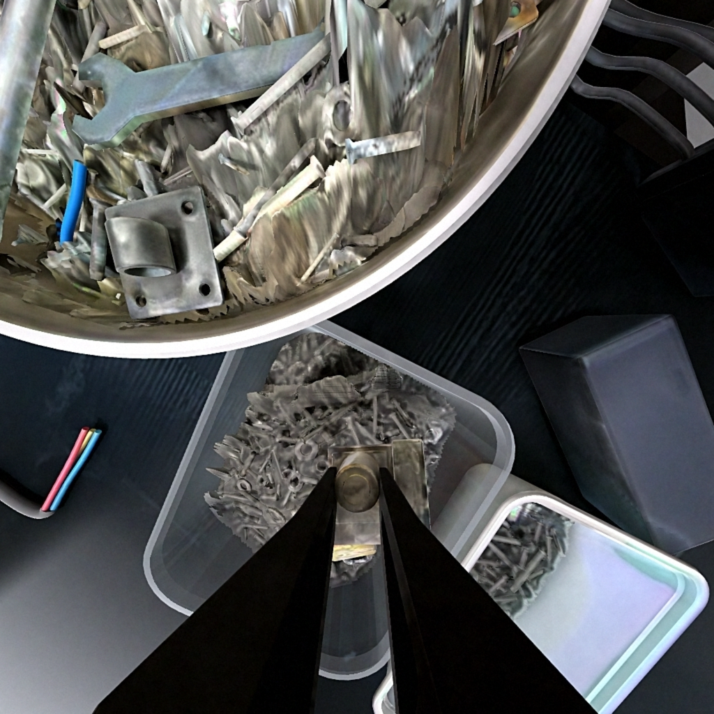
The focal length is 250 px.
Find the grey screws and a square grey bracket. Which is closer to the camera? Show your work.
Grey screws: at (309, 379), depth ~ 16.8 cm
Square grey bracket: at (173, 268), depth ~ 7.6 cm
Compare the depths: 7.6 < 16.8
Closer: square grey bracket
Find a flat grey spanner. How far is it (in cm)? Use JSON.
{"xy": [139, 90], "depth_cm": 7.3}
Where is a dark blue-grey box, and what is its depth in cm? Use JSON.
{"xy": [643, 454], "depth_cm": 12.8}
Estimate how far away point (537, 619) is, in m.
0.18
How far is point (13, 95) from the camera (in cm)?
8.1
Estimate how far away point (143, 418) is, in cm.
19.1
